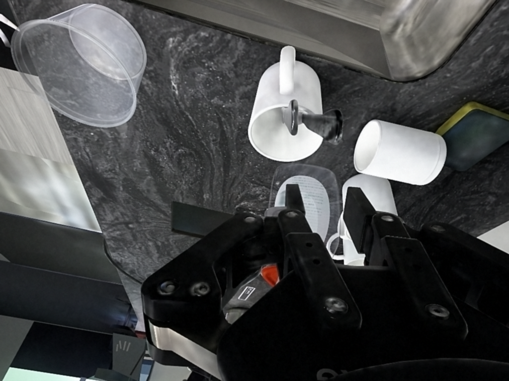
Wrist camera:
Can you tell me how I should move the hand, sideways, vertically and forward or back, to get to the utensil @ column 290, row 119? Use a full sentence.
The hand-frame displacement from the fingertips to the utensil @ column 290, row 119 is 2.1 cm left, 4.4 cm up and 1.7 cm forward.
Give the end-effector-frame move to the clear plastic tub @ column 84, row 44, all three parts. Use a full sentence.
The gripper-frame move from the fingertips to the clear plastic tub @ column 84, row 44 is 25.4 cm left, 9.7 cm up and 21.0 cm forward.
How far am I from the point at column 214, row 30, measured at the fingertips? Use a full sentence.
The straight-line distance between the gripper tips and the point at column 214, row 30 is 24.3 cm.
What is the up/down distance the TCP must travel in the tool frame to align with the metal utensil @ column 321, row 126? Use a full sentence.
In the wrist camera image, the vertical offset of the metal utensil @ column 321, row 126 from the gripper's pointing line is 3.6 cm up.
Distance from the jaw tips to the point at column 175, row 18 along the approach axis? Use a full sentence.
Projected onto the approach axis, the distance from the fingertips to the point at column 175, row 18 comes to 19.2 cm.
